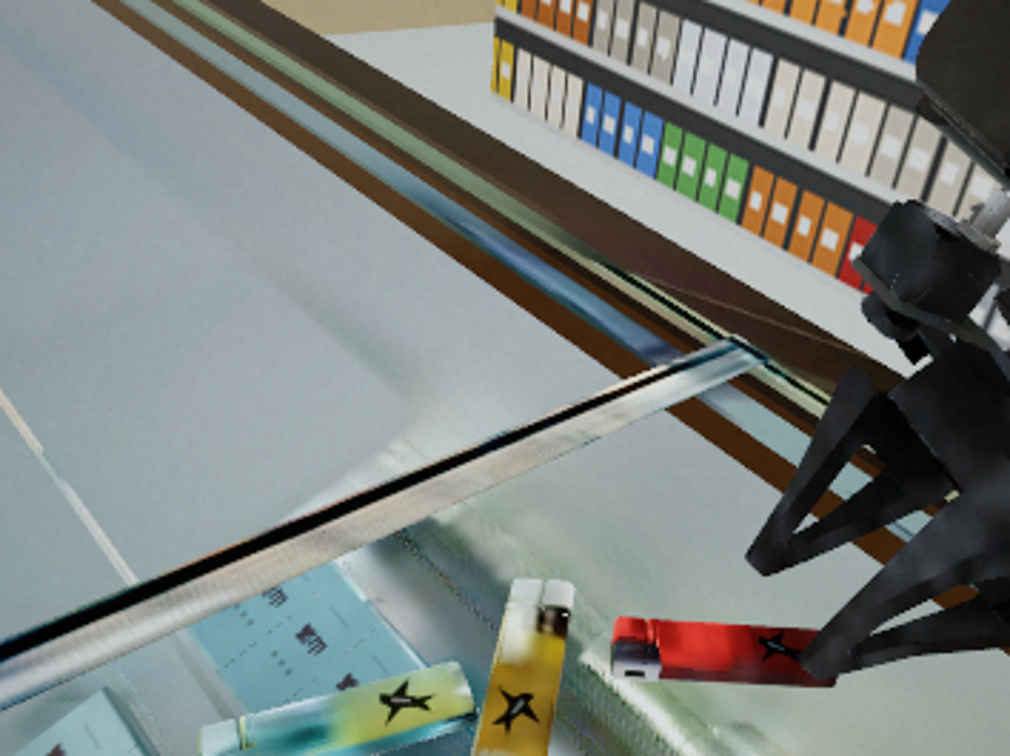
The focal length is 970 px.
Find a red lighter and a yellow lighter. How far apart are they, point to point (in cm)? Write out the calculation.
Red lighter: pixel (751, 666), depth ≈ 34.0 cm
Yellow lighter: pixel (517, 691), depth ≈ 31.5 cm
Gap in the image plane ≈ 7.8 cm
Depth gap = 34.0 − 31.5 = 2.5 cm
Straight-line distance = √(gap in the image plane² + depth gap²) = √(7.8² + 2.5²) = 8.2 cm
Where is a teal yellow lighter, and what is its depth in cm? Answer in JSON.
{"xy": [232, 751], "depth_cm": 28.4}
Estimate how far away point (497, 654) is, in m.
0.327
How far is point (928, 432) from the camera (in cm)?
30.0
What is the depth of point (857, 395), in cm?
32.6
